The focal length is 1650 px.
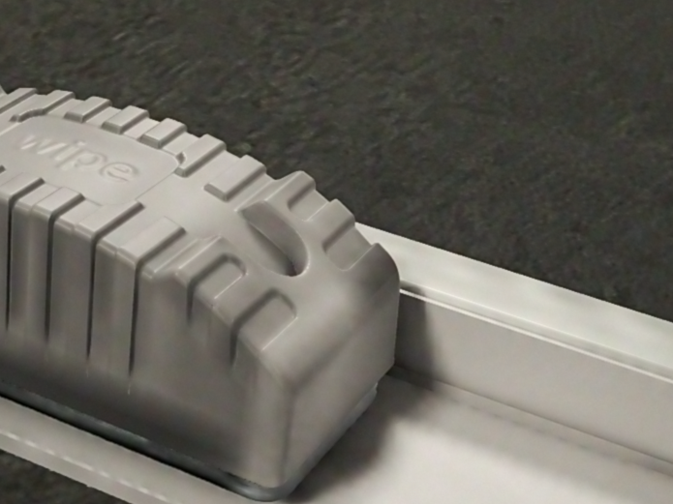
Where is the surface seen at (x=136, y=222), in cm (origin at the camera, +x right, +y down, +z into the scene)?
(-4.1, -0.6, 33.9)

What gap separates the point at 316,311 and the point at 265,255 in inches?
0.74

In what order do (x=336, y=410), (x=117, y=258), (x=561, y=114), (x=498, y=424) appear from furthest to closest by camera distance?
(x=561, y=114), (x=498, y=424), (x=336, y=410), (x=117, y=258)

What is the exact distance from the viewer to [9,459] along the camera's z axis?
1.41m

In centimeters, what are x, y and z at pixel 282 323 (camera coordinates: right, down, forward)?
(-1.1, 1.4, 33.1)

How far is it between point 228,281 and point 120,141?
0.179 ft

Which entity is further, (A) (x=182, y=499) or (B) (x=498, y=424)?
(B) (x=498, y=424)

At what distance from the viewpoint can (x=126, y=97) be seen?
6.750ft

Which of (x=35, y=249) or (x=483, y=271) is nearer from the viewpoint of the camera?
(x=35, y=249)

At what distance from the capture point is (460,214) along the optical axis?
1873mm

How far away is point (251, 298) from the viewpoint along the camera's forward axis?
32.8 cm

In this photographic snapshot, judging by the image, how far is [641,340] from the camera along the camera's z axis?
365 mm

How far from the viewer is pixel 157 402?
337 mm

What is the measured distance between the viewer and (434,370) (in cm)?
38.1

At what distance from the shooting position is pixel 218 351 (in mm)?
325

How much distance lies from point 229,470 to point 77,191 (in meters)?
0.07

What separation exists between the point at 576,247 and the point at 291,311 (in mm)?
1523
